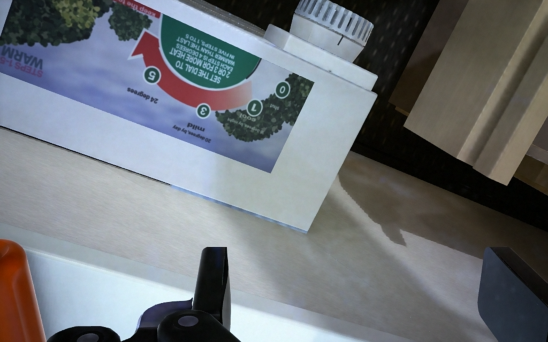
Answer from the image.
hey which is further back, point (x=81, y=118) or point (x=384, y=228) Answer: point (x=384, y=228)
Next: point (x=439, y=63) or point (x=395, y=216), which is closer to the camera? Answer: point (x=439, y=63)
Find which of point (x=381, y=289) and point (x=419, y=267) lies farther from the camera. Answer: point (x=419, y=267)
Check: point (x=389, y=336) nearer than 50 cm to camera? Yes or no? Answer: yes
